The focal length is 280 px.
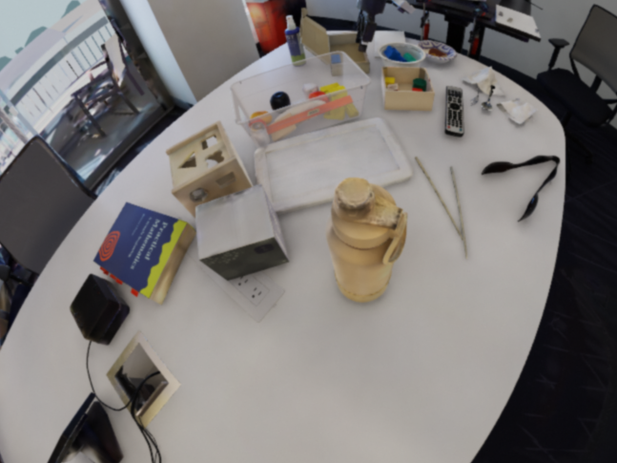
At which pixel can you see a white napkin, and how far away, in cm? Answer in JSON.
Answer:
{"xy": [483, 83], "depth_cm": 64.4}

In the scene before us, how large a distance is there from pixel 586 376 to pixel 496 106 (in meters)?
1.401

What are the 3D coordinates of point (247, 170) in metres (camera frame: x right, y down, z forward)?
(-0.148, -0.146, 0.650)

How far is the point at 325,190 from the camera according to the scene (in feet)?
1.865

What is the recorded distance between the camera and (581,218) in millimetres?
1110

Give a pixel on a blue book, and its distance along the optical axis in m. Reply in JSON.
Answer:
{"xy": [128, 252], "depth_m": 0.548}

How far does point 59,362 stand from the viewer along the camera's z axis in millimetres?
488

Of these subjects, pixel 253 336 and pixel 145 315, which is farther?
pixel 145 315

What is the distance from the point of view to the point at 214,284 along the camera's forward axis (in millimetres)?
529

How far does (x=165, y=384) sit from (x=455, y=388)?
1.719 ft

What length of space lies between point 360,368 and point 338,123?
0.564 m

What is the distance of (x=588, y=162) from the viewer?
122.0 cm

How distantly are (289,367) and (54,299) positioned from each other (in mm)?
754

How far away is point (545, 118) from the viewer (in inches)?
22.77

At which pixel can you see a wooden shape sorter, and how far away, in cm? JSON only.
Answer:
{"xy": [201, 176], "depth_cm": 47.2}

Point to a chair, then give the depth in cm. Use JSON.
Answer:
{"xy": [592, 103], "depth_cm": 87.8}

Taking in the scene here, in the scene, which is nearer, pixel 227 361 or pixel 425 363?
pixel 425 363

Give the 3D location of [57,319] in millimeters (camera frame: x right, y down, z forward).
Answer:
(-729, 268, 550)

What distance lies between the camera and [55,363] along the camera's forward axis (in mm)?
488

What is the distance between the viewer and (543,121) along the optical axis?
1.885 ft
